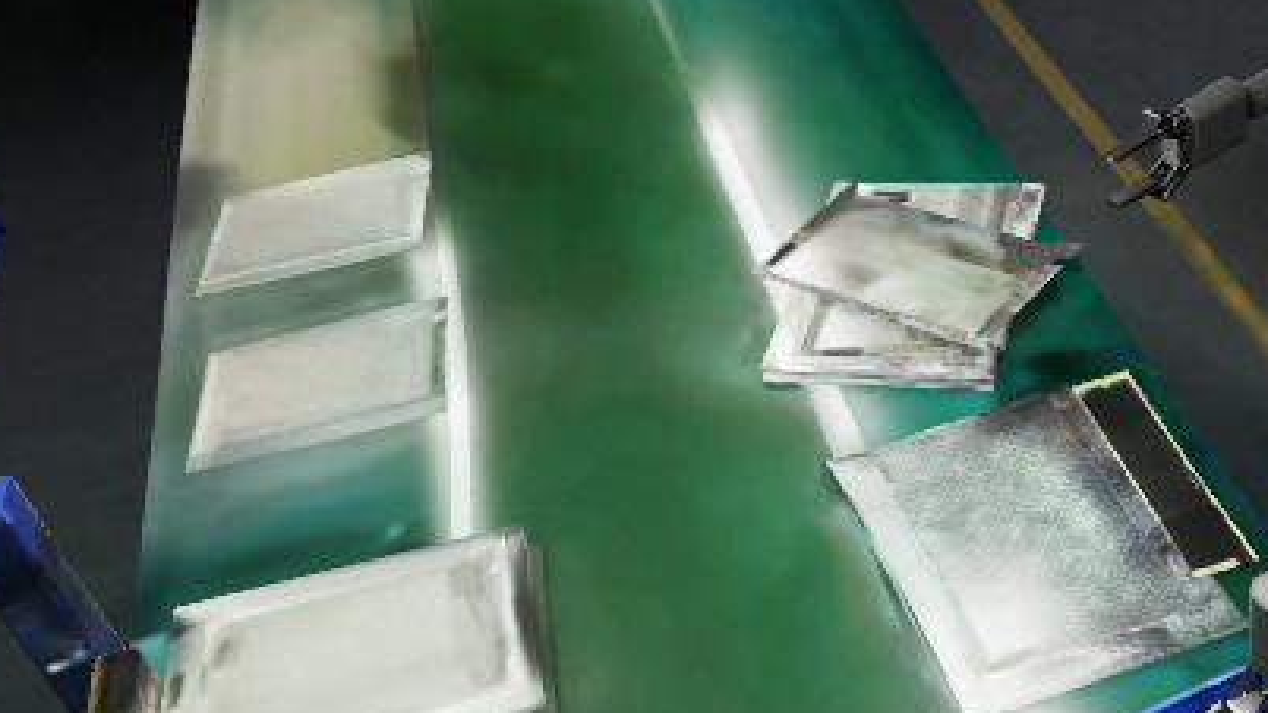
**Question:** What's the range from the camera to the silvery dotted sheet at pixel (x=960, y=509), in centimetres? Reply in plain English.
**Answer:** Maybe 178 centimeters.

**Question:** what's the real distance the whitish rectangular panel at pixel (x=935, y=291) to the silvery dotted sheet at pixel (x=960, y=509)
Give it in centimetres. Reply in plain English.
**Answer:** roughly 36 centimeters

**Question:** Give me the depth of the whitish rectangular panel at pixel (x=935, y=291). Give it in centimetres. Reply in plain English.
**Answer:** The depth is 203 centimeters.

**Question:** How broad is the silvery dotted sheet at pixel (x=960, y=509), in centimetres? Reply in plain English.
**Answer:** 28 centimeters wide.

